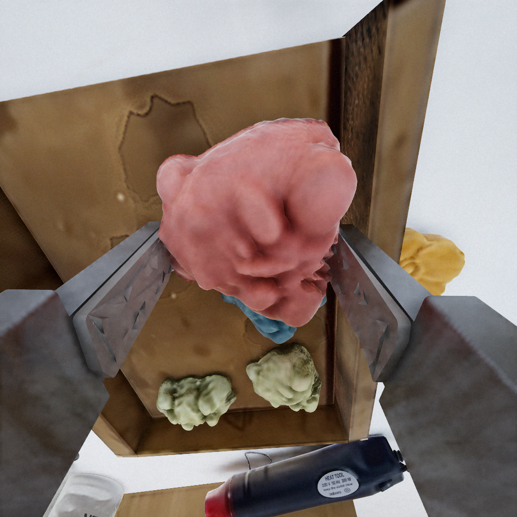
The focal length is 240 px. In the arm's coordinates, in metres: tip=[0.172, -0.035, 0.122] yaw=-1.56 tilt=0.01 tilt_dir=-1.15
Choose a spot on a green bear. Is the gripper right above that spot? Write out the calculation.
Green bear: at (185, 401)
Spot straight below the gripper: (253, 206)
Gap right in the image ~ -0.045 m
Gap up in the image ~ -0.127 m
Image right, in the arm's axes = (cos(yaw), sin(yaw)) = (cos(-1.56), sin(-1.56)) = (0.011, -1.000)
Image up, in the arm's axes = (-sin(yaw), cos(yaw)) = (1.000, 0.011)
Move = gap right * image right + gap up * image up = -0.045 * (0.011, -1.000) + (-0.127) * (1.000, 0.011) = (-0.127, 0.044) m
Goal = tip + move = (0.172, -0.035) + (-0.127, 0.044) = (0.045, 0.009) m
Distance to move = sqrt((-0.127)**2 + 0.044**2) = 0.134 m
Lined up (within 0.02 m)? 0.134 >= 0.02, so no
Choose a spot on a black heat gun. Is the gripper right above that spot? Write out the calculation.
Black heat gun: at (304, 473)
Spot straight below the gripper: (253, 206)
Gap right in the image ~ 0.055 m
Gap up in the image ~ -0.301 m
Image right, in the arm's axes = (cos(yaw), sin(yaw)) = (cos(-1.56), sin(-1.56)) = (0.011, -1.000)
Image up, in the arm's axes = (-sin(yaw), cos(yaw)) = (1.000, 0.011)
Move = gap right * image right + gap up * image up = 0.055 * (0.011, -1.000) + (-0.301) * (1.000, 0.011) = (-0.300, -0.058) m
Goal = tip + move = (0.172, -0.035) + (-0.300, -0.058) = (-0.128, -0.093) m
Distance to move = sqrt((-0.300)**2 + (-0.058)**2) = 0.306 m
Lined up (within 0.02 m)? 0.306 >= 0.02, so no
